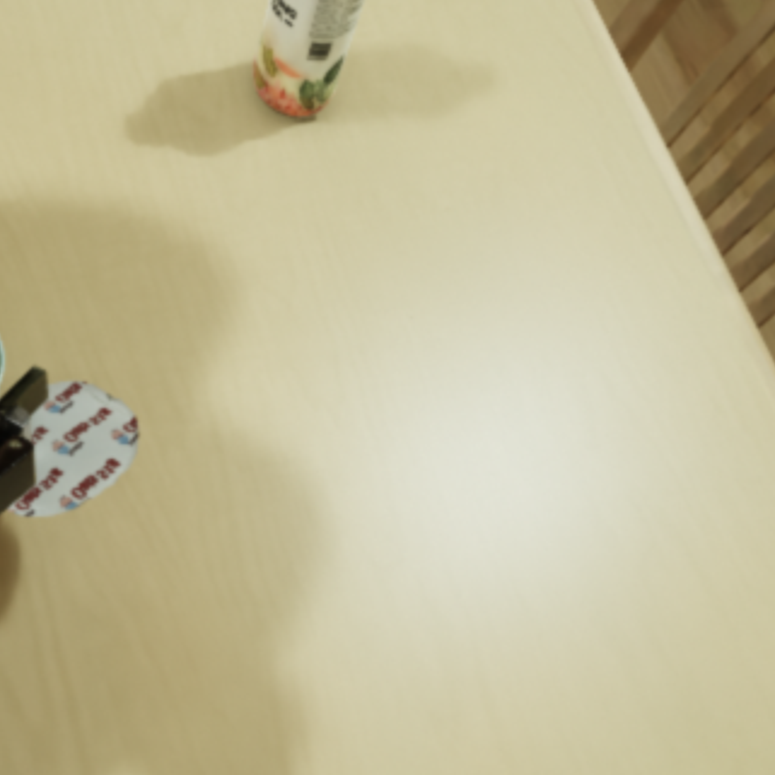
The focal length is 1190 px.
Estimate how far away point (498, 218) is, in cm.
95.4
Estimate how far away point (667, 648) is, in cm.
86.3
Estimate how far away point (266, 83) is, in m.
0.909
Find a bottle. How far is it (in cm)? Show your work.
Pixel: (300, 30)
Edges: (263, 24), (347, 52)
Apparent size = √((347 - 263)² + (52 - 24)²) = 89 px
True size ≈ 6.4 cm
Depth = focal length · true size / apparent size = 1190 · 6.4 / 89 = 85.6 cm
